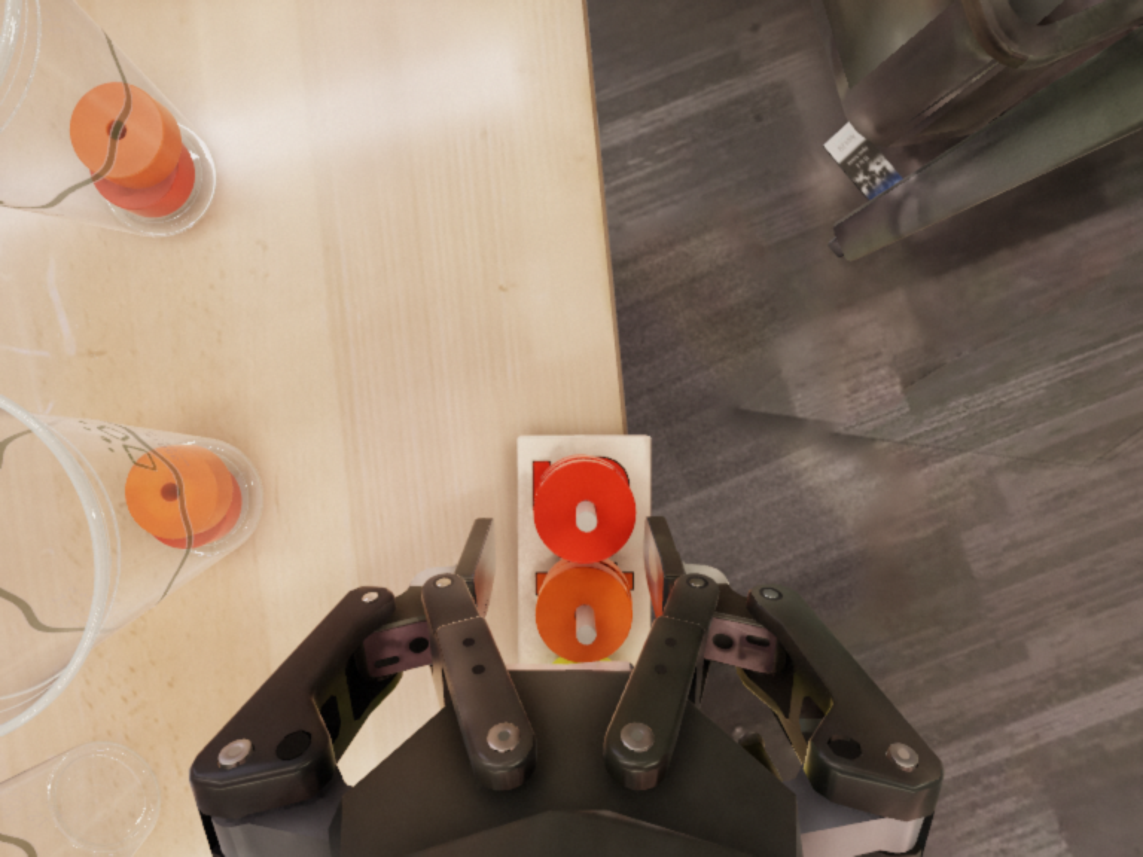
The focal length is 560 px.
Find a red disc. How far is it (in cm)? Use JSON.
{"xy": [558, 540], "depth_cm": 20.1}
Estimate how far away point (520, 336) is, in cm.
24.2
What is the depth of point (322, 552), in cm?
24.6
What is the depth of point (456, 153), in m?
0.240
